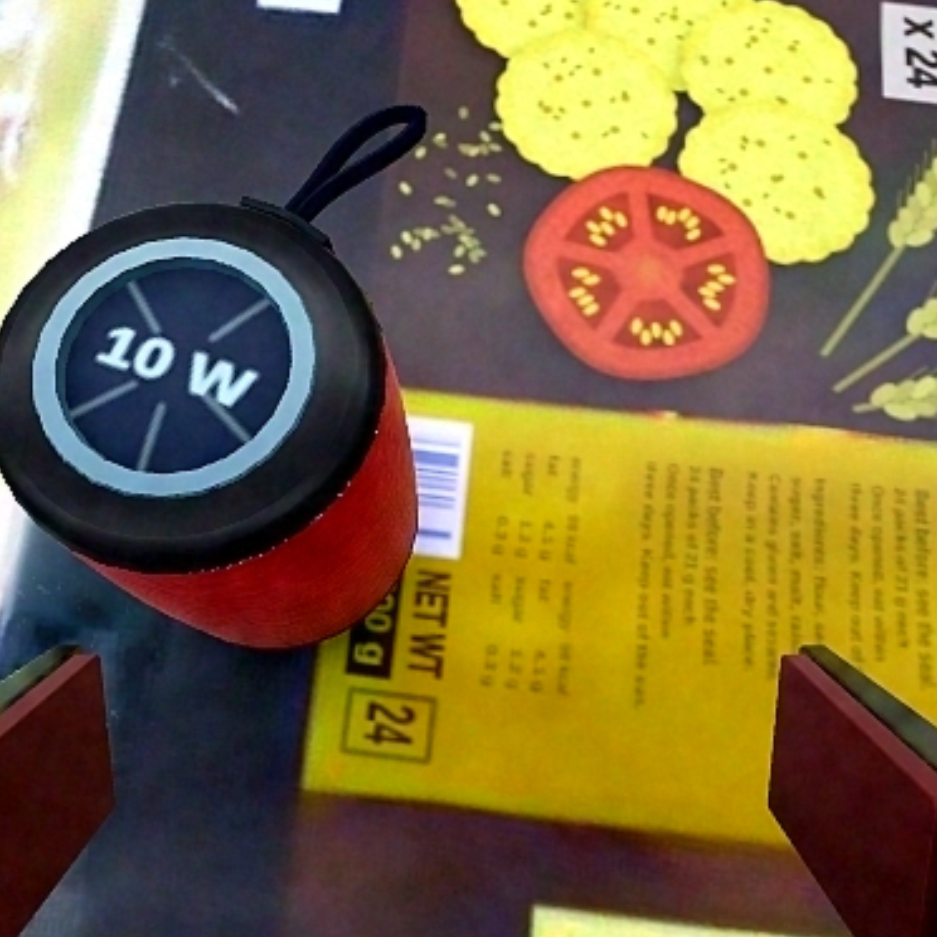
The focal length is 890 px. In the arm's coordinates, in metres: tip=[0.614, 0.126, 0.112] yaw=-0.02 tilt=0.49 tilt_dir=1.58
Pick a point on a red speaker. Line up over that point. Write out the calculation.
Red speaker: pixel (122, 399)
Going straight down, the gripper lands at: (455, 759)
Error right in the image ≈ -0.058 m
Error up in the image ≈ 0.059 m
Image right, in the arm's axes = (cos(yaw), sin(yaw)) = (cos(-0.02), sin(-0.02)) = (1.000, -0.020)
Image up, in the arm's axes = (-sin(yaw), cos(yaw)) = (0.020, 1.000)
Move = error right × image right + error up × image up = -0.058 × (1.000, -0.020) + 0.059 × (0.020, 1.000) = (-0.057, 0.060) m
Target = tip + move = (0.614, 0.126) + (-0.057, 0.060) = (0.557, 0.186) m
Length of the move = √((-0.057)² + 0.060²) = 0.083 m
Already lined up (within 0.02 m)? 0.083 ≥ 0.02, so no
